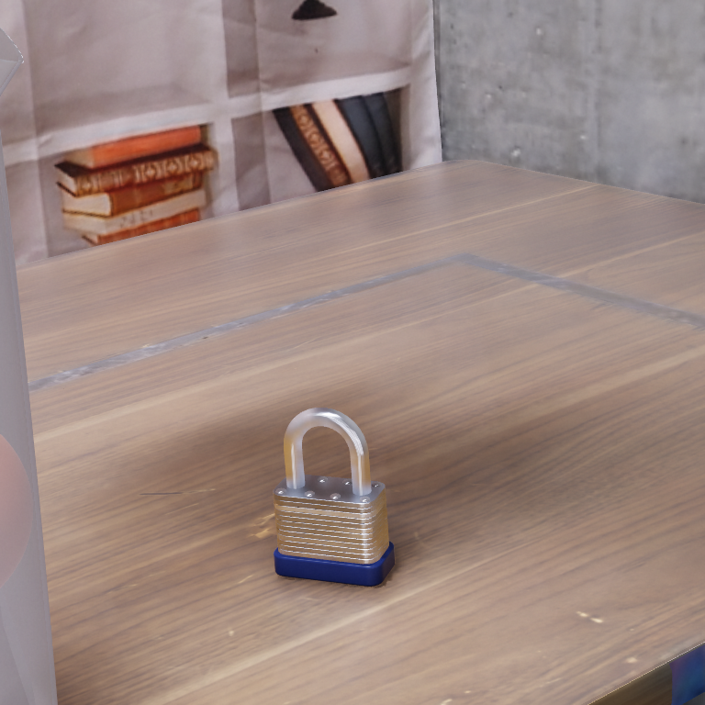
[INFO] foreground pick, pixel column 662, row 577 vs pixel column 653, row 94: pixel column 662, row 577
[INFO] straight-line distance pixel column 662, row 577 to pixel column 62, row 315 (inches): 21.5
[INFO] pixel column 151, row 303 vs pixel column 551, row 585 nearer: pixel column 551, row 585
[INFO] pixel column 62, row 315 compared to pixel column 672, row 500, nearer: pixel column 672, row 500
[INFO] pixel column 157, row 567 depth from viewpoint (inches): 27.0
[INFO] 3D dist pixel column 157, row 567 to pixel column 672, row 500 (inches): 9.6
